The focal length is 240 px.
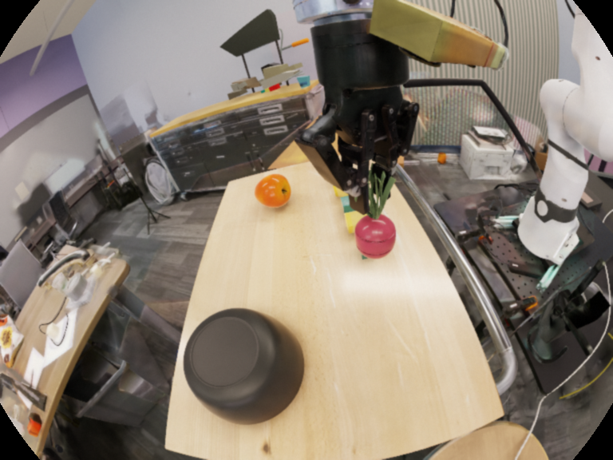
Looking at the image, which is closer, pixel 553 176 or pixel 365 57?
pixel 365 57

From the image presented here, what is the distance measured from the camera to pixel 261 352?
0.244 meters

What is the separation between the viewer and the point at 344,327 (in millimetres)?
314

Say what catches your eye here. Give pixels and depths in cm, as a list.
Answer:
- black bowl (219,357): 24.7 cm
- red toy radish (379,238): 26.2 cm

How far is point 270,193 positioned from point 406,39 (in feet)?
1.479

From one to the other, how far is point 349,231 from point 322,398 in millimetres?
286

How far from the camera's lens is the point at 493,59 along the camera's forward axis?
4.05 inches

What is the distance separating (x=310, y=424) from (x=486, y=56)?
379 millimetres

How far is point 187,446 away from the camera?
0.681 ft

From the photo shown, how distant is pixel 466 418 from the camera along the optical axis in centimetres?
17.7

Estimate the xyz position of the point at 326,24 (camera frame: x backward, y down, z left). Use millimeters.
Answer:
(-119, -136, -13)

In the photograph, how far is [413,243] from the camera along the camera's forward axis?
0.395m

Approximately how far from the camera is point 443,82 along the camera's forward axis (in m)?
0.554

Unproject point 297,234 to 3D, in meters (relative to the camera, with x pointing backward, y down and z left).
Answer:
(-0.478, 0.009, 0.018)

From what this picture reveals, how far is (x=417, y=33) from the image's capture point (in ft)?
0.221

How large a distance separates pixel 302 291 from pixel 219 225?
0.299 metres

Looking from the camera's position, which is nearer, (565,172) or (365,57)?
(365,57)

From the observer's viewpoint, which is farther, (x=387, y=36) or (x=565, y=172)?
(x=565, y=172)
